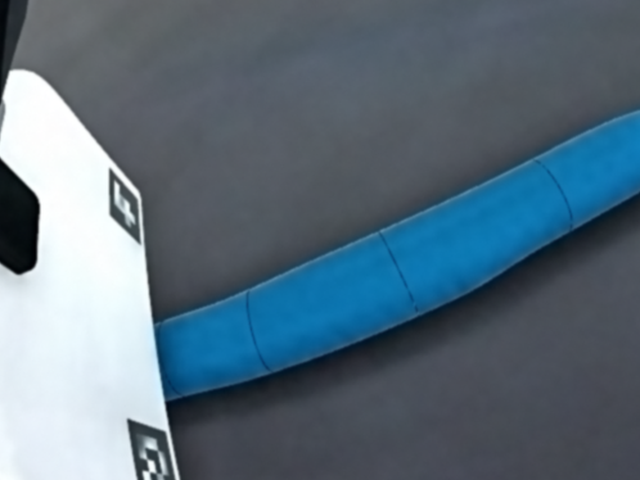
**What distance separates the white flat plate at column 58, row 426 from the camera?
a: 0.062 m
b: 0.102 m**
b

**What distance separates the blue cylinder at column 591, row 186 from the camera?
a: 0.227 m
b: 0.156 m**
b

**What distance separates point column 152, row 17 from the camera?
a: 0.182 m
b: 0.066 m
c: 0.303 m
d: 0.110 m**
c

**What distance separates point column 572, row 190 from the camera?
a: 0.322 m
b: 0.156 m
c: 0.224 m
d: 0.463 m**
b

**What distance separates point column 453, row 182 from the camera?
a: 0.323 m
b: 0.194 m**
b

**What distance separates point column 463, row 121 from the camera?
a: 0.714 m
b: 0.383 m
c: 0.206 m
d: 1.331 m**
c

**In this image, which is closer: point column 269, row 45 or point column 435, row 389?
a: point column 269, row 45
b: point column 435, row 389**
b

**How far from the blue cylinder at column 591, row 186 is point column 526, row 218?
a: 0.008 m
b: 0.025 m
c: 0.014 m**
b

